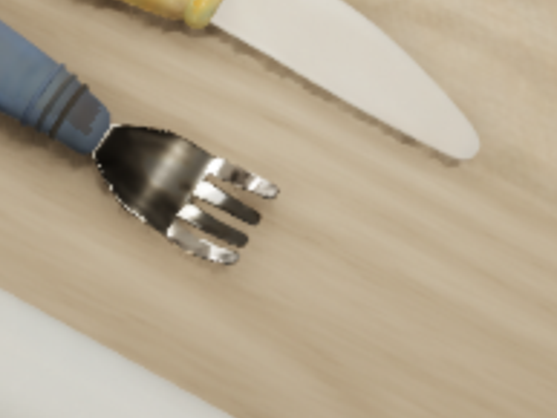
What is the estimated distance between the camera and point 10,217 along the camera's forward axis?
0.271 metres

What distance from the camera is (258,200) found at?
286 mm

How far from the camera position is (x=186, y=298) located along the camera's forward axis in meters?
0.274

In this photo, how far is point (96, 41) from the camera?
0.956ft

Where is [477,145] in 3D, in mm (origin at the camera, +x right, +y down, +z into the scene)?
(52, -17, 299)

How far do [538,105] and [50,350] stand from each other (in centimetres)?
17.7

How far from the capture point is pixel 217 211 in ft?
0.929

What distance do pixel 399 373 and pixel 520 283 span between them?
0.133ft

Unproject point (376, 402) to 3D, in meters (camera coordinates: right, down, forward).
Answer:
(0.023, 0.046, 0.276)

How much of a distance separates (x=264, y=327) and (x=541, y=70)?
108 millimetres

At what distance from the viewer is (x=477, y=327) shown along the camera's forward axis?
28.7 centimetres

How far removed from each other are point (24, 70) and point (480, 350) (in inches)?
5.21

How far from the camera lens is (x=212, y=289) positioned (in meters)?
0.277

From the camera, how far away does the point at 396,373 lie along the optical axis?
28.0 cm

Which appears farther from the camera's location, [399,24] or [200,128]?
[399,24]

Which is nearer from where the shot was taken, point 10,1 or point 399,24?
point 10,1

